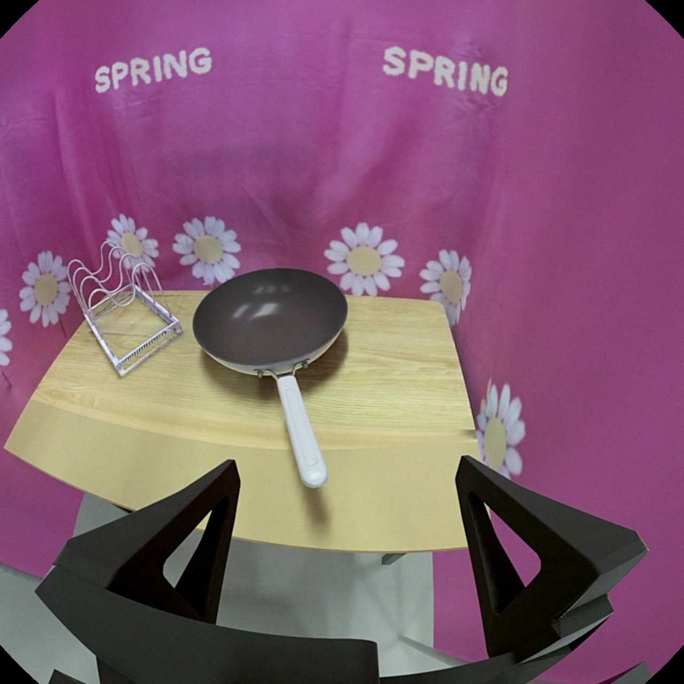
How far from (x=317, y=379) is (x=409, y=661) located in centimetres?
102.8

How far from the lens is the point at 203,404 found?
548 mm

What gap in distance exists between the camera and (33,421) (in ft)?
1.515

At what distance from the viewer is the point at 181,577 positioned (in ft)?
0.256

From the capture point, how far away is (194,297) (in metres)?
0.801

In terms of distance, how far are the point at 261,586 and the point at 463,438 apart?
90.9 cm

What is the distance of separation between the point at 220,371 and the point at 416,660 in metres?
1.118

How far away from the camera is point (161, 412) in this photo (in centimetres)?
52.6

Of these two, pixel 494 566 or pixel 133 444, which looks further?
pixel 133 444

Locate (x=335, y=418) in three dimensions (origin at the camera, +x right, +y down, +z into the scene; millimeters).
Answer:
(-11, 134, 541)

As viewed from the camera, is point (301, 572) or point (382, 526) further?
point (301, 572)

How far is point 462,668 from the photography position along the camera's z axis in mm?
48

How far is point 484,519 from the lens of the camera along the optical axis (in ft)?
0.306

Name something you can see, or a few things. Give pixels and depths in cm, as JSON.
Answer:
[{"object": "dark wok", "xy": [274, 326], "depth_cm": 70.7}, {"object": "wire rack", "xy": [142, 294], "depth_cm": 74.8}]

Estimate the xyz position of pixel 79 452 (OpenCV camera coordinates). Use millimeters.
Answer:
(-509, 215, 435)

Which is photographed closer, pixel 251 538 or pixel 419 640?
pixel 251 538

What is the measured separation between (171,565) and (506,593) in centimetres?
128.7

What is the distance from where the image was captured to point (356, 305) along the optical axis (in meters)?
0.784
